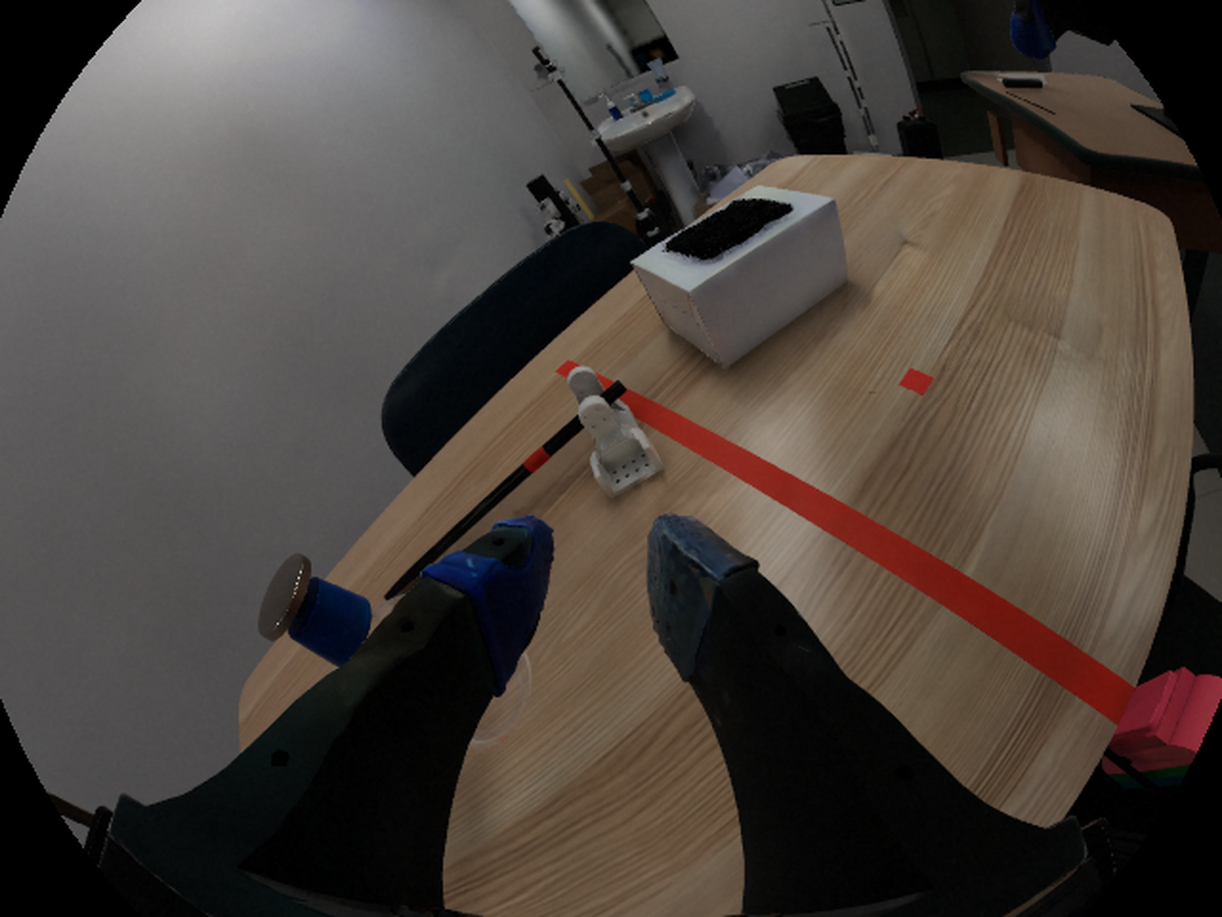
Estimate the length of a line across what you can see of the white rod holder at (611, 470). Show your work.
Actual size ≈ 9.9 cm
Opposite edges: (571, 370), (636, 483)
Size in the image = √((636 - 571)² + (483 - 370)²) = 130 px
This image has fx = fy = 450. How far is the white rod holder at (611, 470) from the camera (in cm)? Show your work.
Depth = focal length × actual size / size in the image = 450 × 9.9 / 130 = 34.3 cm
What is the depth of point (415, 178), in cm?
117.1
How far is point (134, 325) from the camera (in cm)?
48.1
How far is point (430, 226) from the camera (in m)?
1.22
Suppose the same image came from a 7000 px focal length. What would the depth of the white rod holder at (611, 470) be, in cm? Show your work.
Depth = focal length × actual size / size in the image = 7000 × 9.9 / 130 = 533.1 cm
